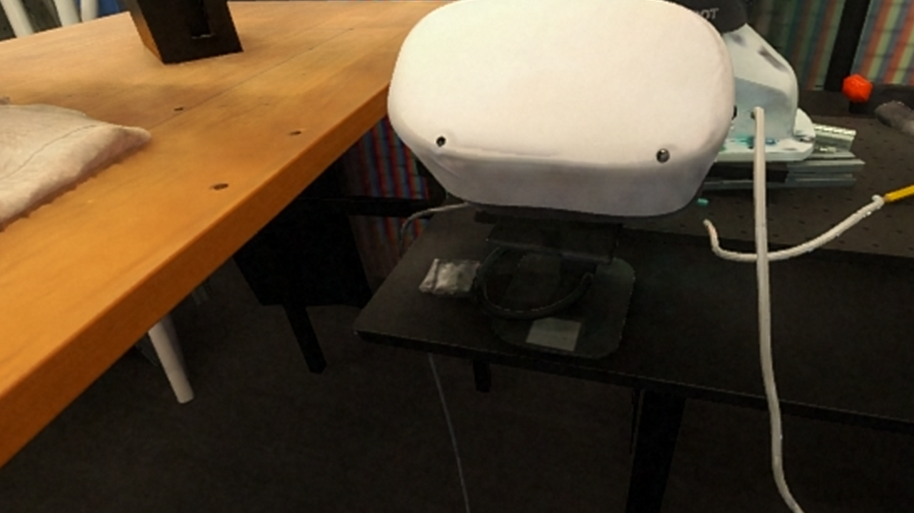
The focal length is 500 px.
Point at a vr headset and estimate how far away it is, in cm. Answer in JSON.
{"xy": [538, 129], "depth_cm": 21.8}
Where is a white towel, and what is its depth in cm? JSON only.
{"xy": [5, 162], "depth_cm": 28.8}
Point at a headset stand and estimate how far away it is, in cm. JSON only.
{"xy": [567, 251], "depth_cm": 27.4}
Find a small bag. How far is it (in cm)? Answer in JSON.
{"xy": [463, 276], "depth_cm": 39.5}
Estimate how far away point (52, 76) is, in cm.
50.3
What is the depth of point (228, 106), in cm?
40.9
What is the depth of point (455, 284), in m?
0.388
